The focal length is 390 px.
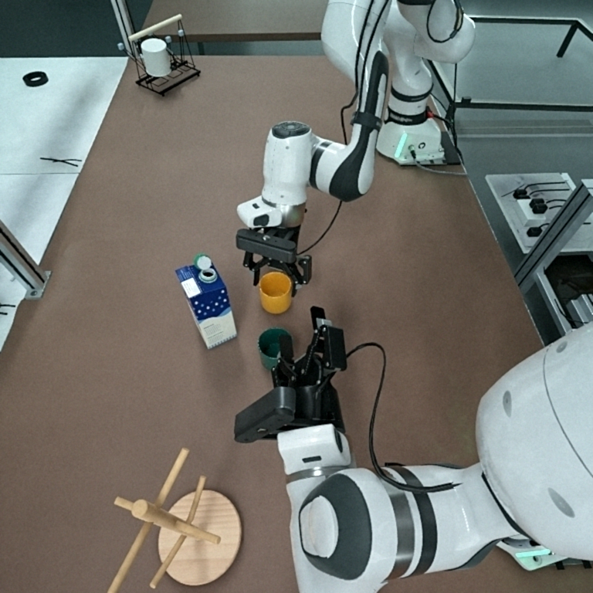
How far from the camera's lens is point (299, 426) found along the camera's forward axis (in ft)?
1.595

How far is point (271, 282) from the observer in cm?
93.6

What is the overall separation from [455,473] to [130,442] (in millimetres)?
609

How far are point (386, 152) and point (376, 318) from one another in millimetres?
616

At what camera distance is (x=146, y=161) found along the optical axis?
1261 millimetres

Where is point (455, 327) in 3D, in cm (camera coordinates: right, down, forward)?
(36.7, 7.2, 91.2)

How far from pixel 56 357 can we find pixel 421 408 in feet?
2.576

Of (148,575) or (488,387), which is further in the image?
(488,387)

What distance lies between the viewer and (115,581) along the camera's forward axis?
1.223ft

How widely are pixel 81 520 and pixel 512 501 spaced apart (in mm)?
735

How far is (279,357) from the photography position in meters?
0.605

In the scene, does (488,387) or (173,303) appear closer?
(488,387)

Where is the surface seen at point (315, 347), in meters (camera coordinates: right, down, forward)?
(0.026, 0.069, 0.535)

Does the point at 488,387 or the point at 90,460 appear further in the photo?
the point at 488,387

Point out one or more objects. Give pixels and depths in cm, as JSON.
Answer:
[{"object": "yellow mug", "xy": [272, 299], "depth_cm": 87.4}, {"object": "socket box", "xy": [530, 220], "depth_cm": 163.5}, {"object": "white cup", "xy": [154, 53], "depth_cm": 135.0}, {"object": "black wire rack", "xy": [164, 24], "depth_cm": 141.8}, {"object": "wooden mug stand", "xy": [187, 535], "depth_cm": 57.2}]

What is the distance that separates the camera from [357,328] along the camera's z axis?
909 mm

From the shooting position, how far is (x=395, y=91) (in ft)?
3.682

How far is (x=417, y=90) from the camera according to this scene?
1.095 metres
